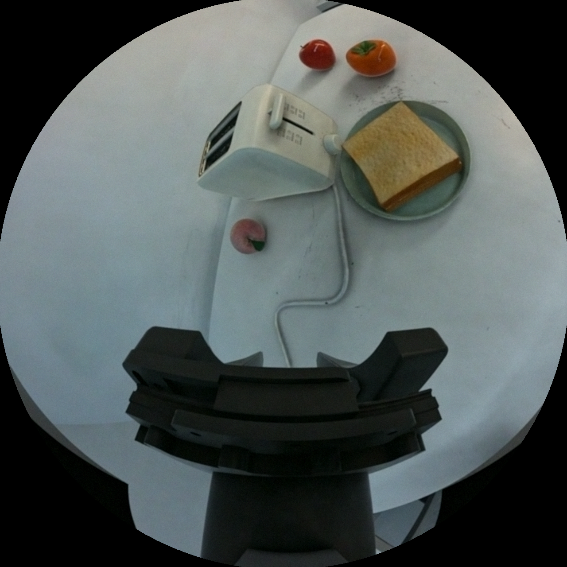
Give an estimate of the distance between the pink peach at 253,235 and the red apple at 325,64.
Answer:
16.9 inches
what is distance of the white toaster at 293,135 to the camera
Answer:
7.4 inches
The white power cord at 343,251 or the pink peach at 253,235, which one's closer?
Answer:
the white power cord
What is the distance between the white toaster at 293,135 and the orange persimmon at 361,73, measured point to point?
Answer:
8.3 inches
What distance is the red apple at 325,64 from the camera at?
Answer:
8.7 inches
What depth would a depth sensor at the camera report for the surface at 217,200?
Answer:
21.4 inches
For the log: distance between the surface at 132,271 and the white power cord at 343,251?
Answer:
22.6 inches
